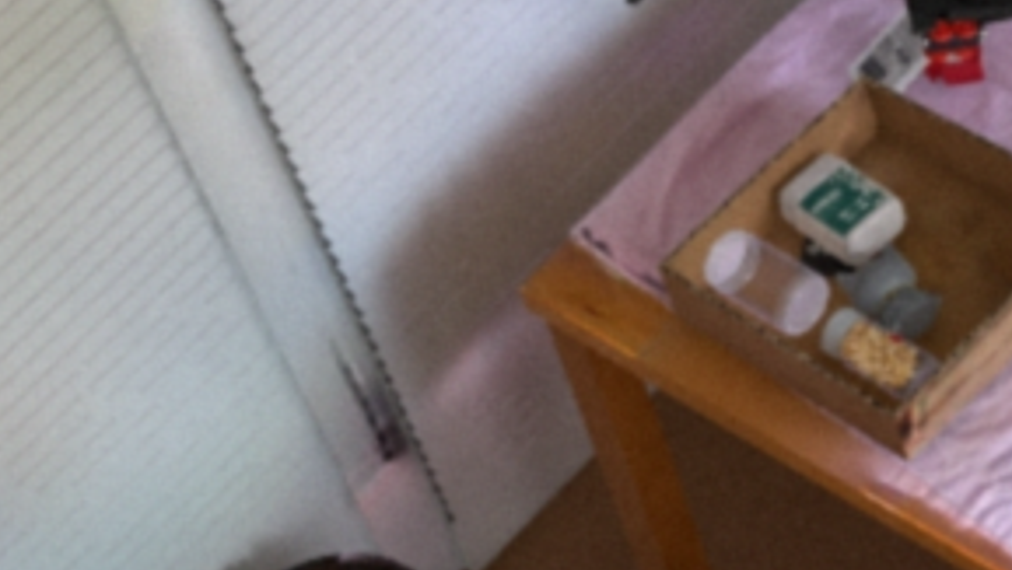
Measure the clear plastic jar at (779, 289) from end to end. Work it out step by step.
Actual span ≈ 10.1 cm
Endpoints: (711, 248), (819, 314)
Apparent span = √((819 - 711)² + (314 - 248)²) = 127 px
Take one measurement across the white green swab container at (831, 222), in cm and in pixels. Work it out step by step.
Actual span ≈ 6.7 cm
Endpoints: (821, 244), (880, 185)
Apparent span = √((880 - 821)² + (244 - 185)²) = 83 px
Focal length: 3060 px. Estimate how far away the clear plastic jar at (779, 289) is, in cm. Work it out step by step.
Depth = focal length · actual span / apparent span = 3060 · 10.1 / 127 = 243.4 cm
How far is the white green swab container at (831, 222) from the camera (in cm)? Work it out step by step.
Depth = focal length · actual span / apparent span = 3060 · 6.7 / 83 = 247.0 cm
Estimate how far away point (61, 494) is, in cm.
254.8
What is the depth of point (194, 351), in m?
2.596
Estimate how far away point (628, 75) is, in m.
2.845
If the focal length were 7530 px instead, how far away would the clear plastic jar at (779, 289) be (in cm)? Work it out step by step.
Depth = focal length · actual span / apparent span = 7530 · 10.1 / 127 = 598.8 cm
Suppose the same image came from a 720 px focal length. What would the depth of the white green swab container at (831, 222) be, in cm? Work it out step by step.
Depth = focal length · actual span / apparent span = 720 · 6.7 / 83 = 58.1 cm
